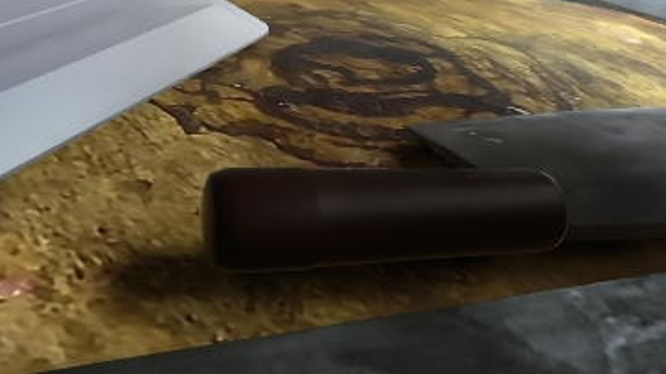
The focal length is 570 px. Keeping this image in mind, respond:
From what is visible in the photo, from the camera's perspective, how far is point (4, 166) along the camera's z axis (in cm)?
19.7

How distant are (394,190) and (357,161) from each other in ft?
0.234

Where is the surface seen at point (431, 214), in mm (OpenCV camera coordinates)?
(28, 8, 174)

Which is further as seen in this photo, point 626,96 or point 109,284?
point 626,96

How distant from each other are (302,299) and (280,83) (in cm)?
14.8

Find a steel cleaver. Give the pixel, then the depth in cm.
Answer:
(615,150), 26.2 cm

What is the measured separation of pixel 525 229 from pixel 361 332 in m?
0.069

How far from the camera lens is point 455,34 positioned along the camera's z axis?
41.2 centimetres

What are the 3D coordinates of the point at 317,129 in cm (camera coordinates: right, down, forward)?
(-0.8, -2.6, 25.8)

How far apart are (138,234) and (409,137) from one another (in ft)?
0.434

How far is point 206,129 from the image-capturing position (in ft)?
0.800

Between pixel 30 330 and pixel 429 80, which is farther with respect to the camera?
pixel 429 80

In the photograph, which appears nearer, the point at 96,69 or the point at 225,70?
the point at 96,69

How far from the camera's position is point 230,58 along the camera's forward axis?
320 millimetres

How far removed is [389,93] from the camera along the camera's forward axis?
304mm

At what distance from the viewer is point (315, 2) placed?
1.470 feet

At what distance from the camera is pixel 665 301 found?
0.172m

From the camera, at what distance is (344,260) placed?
170 millimetres
